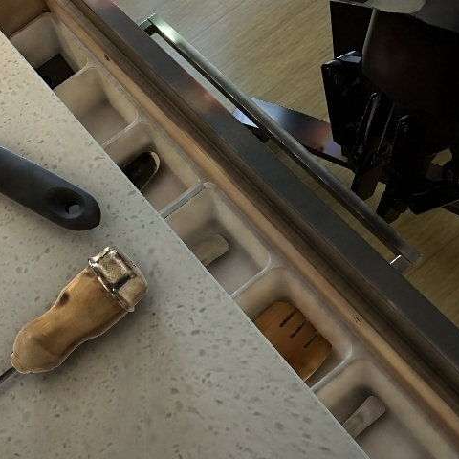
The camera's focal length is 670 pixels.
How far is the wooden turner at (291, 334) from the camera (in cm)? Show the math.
True size ≈ 5.8 cm
Edge pixels: (268, 309), (319, 365)
Size in the image = √((319 - 268)² + (365 - 309)²) = 76 px
Distance from the camera = focal length × true size / size in the image = 670 × 5.8 / 76 = 51.1 cm
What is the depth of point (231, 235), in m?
0.565
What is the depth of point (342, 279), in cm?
44.4
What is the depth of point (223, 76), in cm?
54.7
